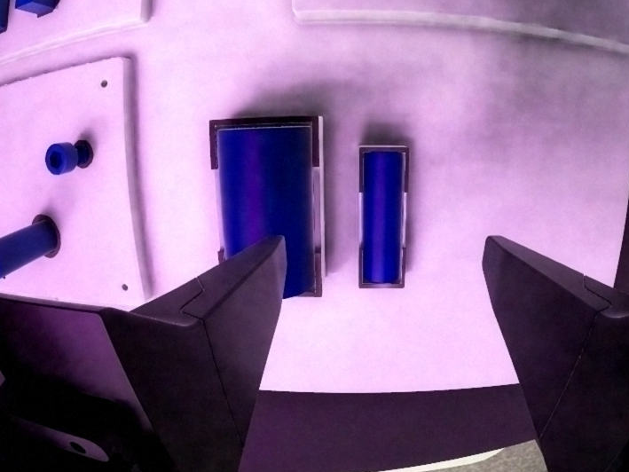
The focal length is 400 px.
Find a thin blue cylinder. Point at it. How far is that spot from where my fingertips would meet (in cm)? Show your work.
Where the fingertips would meet: at (386, 253), depth ≈ 11.1 cm
Thin blue cylinder: at (376, 204), depth ≈ 14.2 cm
Forward = object depth − fingertip depth = 14.2 − 11.1 = 3.1 cm
Right of the fingertips ≈ -0.1 cm
Down from the fingertips ≈ -1.6 cm
Distance = √(forward² + right² + down²) = √(3.1² + (-0.1)² + (-1.6)²) = 3.5 cm
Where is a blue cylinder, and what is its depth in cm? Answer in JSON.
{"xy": [4, 255], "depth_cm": 11.6}
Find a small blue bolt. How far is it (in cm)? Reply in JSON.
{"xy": [66, 154], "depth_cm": 12.4}
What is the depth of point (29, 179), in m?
0.14
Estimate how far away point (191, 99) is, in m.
0.14
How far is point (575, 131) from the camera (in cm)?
14.9
